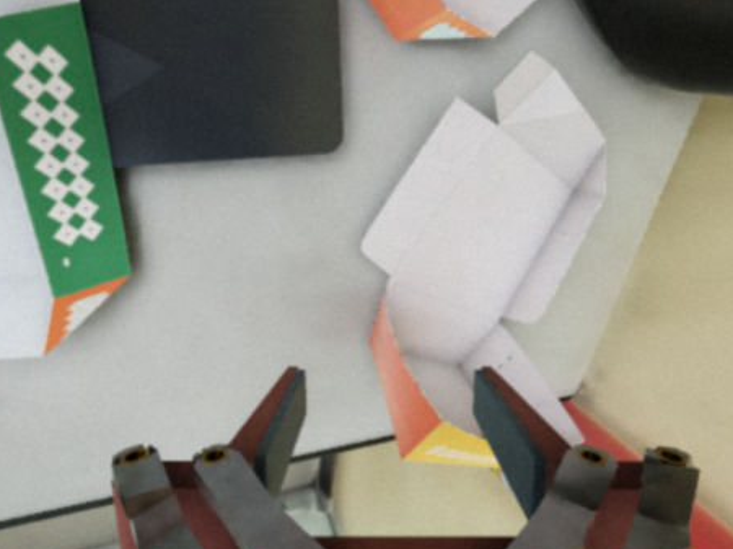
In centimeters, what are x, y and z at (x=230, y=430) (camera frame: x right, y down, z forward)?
(-9.0, 10.5, 25.5)

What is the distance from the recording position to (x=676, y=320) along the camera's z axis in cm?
34.4

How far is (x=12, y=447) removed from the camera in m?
0.209

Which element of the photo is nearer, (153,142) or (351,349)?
(153,142)

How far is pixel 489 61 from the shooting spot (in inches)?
8.36

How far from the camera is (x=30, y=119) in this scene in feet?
0.439

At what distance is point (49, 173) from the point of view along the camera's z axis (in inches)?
5.62

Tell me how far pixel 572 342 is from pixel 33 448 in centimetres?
39.8

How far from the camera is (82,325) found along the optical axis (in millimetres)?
196

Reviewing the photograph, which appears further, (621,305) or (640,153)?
(621,305)

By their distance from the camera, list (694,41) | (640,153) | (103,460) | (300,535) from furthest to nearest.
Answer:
(640,153) → (103,460) → (694,41) → (300,535)

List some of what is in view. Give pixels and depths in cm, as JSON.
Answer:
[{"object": "half folded cardboard box", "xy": [507, 219], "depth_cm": 24.9}, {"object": "black phone", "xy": [245, 57], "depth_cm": 16.5}]

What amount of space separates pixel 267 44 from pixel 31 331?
15.6 centimetres

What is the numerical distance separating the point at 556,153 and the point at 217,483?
238mm

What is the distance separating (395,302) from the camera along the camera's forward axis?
10.00 inches

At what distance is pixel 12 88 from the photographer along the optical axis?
12.7 centimetres

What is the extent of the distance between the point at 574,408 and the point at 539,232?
8.31 inches

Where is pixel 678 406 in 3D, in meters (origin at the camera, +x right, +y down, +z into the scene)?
(0.288, 0.122, 0.345)
